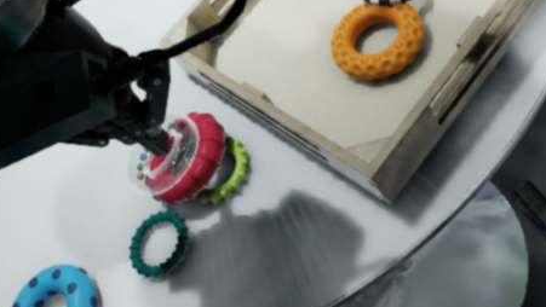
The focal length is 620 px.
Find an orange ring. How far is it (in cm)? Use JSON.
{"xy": [354, 28], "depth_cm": 58.8}
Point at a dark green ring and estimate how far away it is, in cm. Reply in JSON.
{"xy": [178, 250], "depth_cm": 55.4}
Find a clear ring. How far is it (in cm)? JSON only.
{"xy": [180, 155], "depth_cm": 54.4}
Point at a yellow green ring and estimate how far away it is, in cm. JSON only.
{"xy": [210, 193], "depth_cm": 57.2}
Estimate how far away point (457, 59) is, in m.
0.478
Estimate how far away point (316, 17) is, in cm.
64.2
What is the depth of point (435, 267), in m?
1.497
